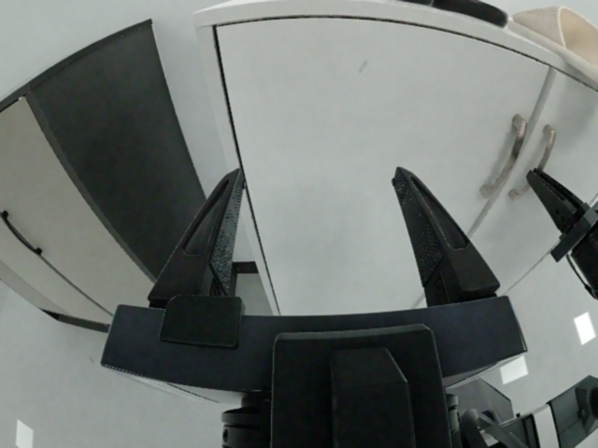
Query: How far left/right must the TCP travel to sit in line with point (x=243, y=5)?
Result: Best guess: 4.5 cm to the left.
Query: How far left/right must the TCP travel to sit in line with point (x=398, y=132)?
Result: Best guess: 7.7 cm to the right.
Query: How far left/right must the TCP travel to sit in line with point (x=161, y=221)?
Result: Best guess: 26.3 cm to the left.
